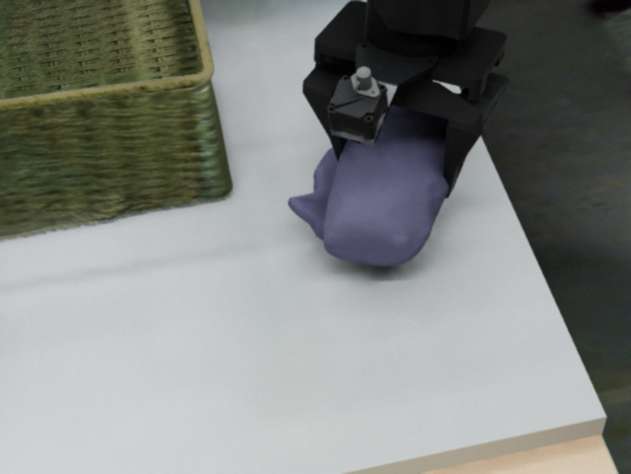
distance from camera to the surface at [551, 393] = 68.0 centimetres
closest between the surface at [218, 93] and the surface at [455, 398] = The surface at [455, 398]
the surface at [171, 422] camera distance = 67.7 centimetres
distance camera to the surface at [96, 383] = 69.6 centimetres
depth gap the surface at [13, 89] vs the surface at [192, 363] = 15.8 centimetres
